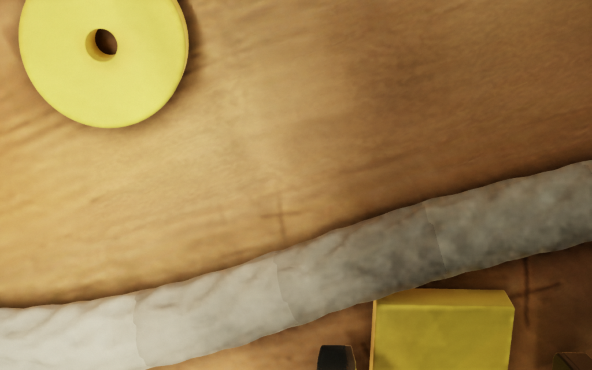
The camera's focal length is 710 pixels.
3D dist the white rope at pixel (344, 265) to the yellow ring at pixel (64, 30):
78 mm
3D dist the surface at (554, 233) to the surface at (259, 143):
68 mm
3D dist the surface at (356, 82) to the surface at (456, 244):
42 mm
